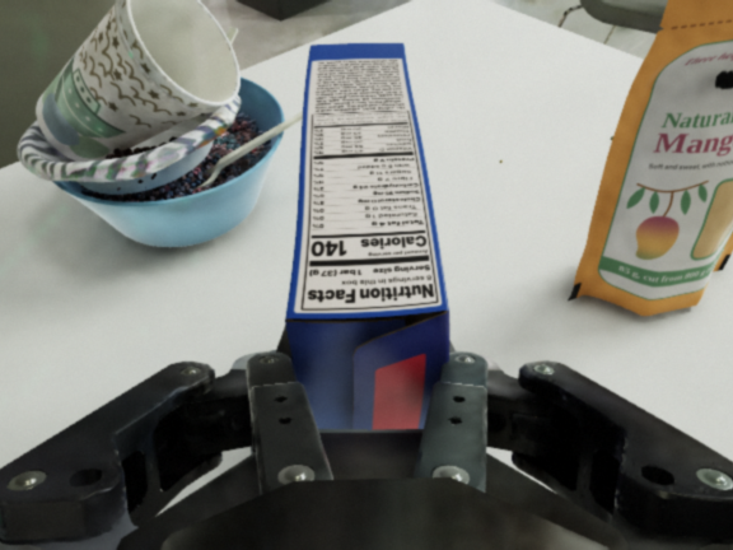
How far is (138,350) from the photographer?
1.215 ft

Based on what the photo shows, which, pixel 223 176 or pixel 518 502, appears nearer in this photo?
pixel 518 502

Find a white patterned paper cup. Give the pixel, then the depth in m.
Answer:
(76,107), 0.371 m

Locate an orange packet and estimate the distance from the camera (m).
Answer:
[710,153], 0.313 m

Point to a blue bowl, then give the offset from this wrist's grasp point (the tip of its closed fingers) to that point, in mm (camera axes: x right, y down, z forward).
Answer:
[157,229], offset (-146, -55, 205)

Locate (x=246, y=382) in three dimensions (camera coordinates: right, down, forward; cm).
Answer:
(-3.1, 2.8, 14.9)

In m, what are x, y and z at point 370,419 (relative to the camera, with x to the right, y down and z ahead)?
(0.001, 0.039, 0.157)

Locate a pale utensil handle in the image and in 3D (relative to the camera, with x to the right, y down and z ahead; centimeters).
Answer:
(241, 150), at (-9.1, -9.0, 41.6)

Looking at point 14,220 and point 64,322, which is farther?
point 14,220

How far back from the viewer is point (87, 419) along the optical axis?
12.0 cm

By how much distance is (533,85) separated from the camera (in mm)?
596

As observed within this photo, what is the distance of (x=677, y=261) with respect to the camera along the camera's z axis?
0.36 metres

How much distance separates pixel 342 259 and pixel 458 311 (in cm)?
25.8

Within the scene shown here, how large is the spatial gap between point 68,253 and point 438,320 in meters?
0.38

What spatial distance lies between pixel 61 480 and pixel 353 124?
0.443 ft

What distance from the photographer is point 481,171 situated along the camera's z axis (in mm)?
499

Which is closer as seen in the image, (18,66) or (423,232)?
(423,232)

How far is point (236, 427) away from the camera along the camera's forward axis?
0.477 ft

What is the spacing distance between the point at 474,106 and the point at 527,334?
0.915ft

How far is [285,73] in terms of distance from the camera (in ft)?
2.02

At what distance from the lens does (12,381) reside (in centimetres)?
35.4
